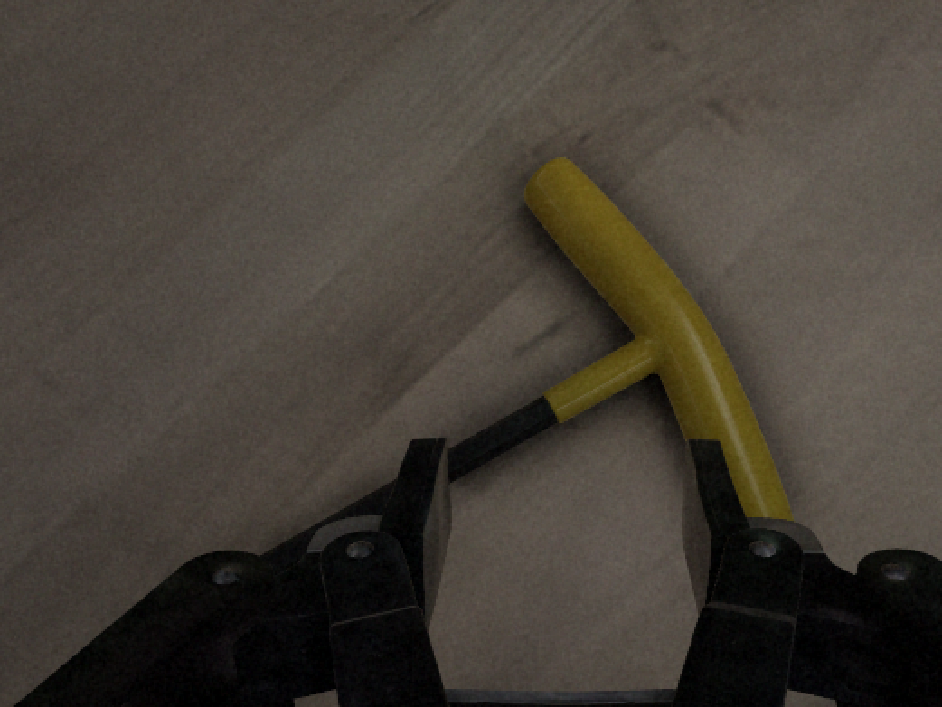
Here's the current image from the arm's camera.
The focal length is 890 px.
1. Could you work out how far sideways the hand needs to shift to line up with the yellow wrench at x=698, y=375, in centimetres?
I'd say 3.7 cm right.
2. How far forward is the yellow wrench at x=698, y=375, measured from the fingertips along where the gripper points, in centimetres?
7.1 cm along the approach axis.
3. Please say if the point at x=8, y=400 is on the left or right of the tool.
Pretty sure it's left.
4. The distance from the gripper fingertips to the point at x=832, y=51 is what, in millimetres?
Estimated at 193 mm.
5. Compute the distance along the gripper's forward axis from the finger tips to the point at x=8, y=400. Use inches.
About 3.2 in, forward only.
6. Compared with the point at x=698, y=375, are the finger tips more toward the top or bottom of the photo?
The finger tips are closer to the bottom edge than the point at x=698, y=375.
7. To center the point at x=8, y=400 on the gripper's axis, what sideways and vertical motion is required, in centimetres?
It's 16.6 cm left and 1.9 cm down.
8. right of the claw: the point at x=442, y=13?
No
